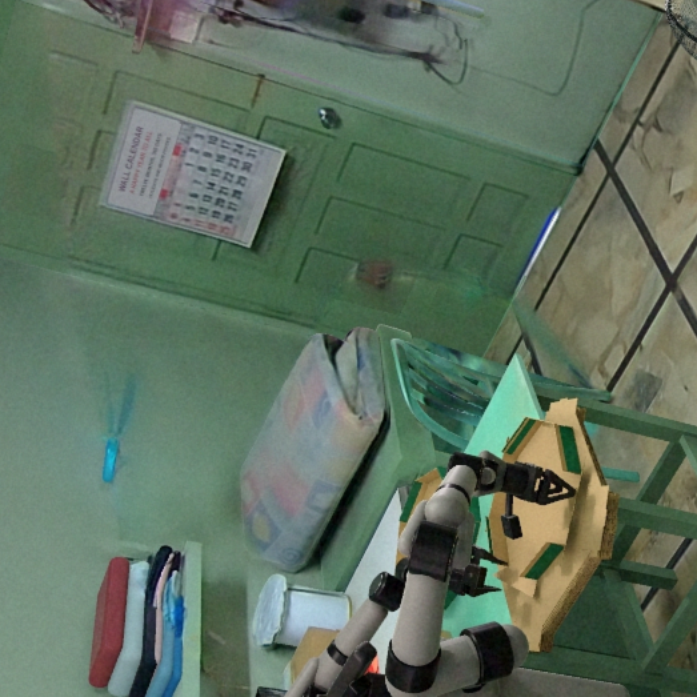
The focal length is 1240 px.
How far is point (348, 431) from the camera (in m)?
3.466
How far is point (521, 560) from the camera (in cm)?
256.9
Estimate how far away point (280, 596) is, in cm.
342.6
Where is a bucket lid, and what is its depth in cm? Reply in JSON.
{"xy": [269, 627], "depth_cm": 340.7}
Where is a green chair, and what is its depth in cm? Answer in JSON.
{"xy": [453, 437], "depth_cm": 352.6}
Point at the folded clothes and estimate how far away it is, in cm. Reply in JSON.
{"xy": [152, 656], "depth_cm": 308.4}
